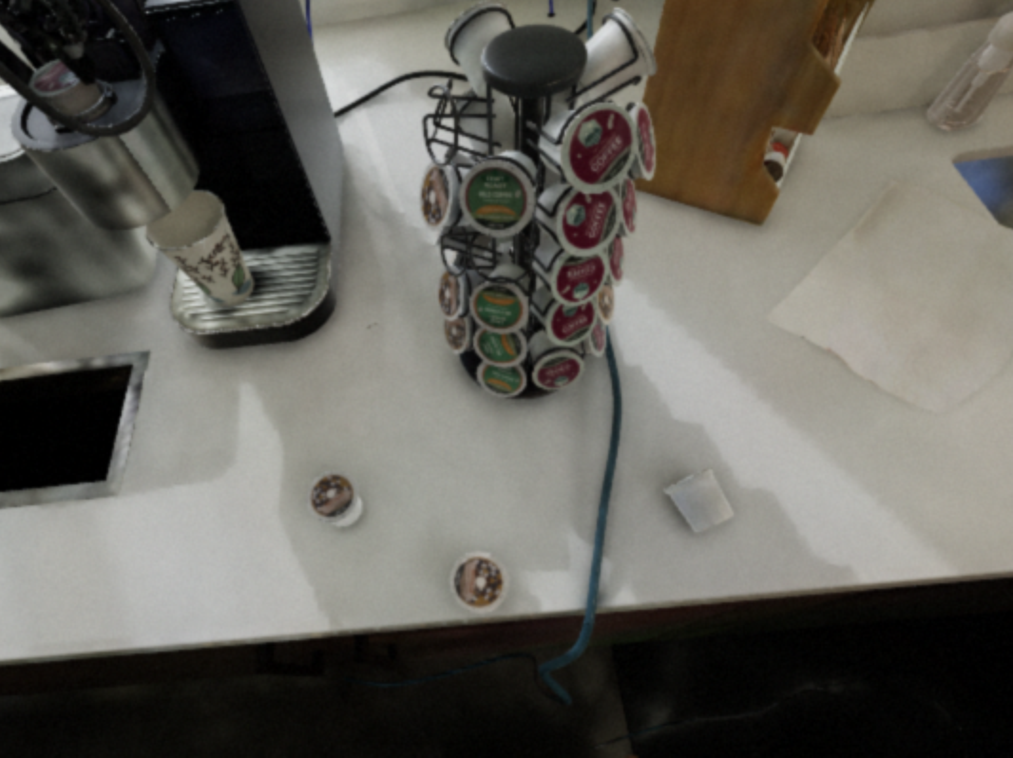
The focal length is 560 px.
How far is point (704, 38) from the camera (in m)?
0.552
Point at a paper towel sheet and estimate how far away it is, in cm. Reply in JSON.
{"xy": [880, 285], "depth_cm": 62.8}
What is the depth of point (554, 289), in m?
0.429
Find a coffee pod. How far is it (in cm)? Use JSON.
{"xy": [451, 289], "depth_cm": 50.5}
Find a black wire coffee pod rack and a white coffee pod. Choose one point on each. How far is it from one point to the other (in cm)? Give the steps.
Black wire coffee pod rack: pixel (529, 67), depth ≈ 34.0 cm
White coffee pod: pixel (485, 574), depth ≈ 48.4 cm
Difference in the image plane ≈ 35.9 cm
Depth difference = 48.4 - 34.0 = 14.4 cm
Straight-line distance = √(difference in the image plane² + depth difference²) = √(35.9² + 14.4²) = 38.7 cm
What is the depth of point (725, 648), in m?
1.216
